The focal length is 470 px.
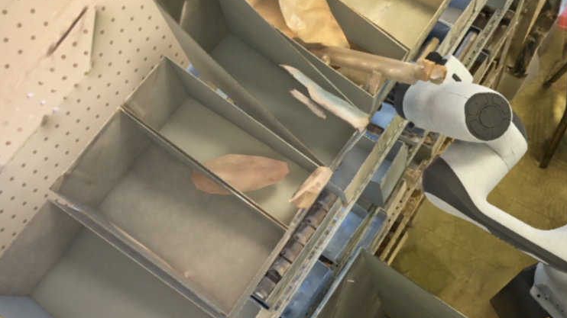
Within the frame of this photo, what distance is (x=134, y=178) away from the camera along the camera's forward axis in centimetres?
79.4

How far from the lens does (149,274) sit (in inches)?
29.09

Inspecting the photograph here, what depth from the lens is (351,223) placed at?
1.286 metres

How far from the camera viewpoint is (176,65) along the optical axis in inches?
27.94

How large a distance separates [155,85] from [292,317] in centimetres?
75.6

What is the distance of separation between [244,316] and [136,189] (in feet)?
1.243

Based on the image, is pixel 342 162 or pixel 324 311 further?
pixel 342 162

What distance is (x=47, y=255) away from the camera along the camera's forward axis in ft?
2.376

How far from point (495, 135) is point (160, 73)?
1.639ft

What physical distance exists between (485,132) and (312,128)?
0.269 meters

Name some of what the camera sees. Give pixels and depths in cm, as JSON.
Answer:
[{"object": "grey bin", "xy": [144, 170], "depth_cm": 79.7}]

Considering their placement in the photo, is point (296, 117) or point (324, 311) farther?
point (324, 311)

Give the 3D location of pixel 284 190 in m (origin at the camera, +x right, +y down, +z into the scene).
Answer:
(0.002, 0.051, 0.772)

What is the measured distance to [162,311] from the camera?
0.721 meters

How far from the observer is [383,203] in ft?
3.972

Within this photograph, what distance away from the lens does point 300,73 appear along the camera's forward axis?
0.725m

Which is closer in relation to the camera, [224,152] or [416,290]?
[224,152]

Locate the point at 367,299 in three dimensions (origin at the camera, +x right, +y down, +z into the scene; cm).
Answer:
(25.4, 42.4, 143.3)
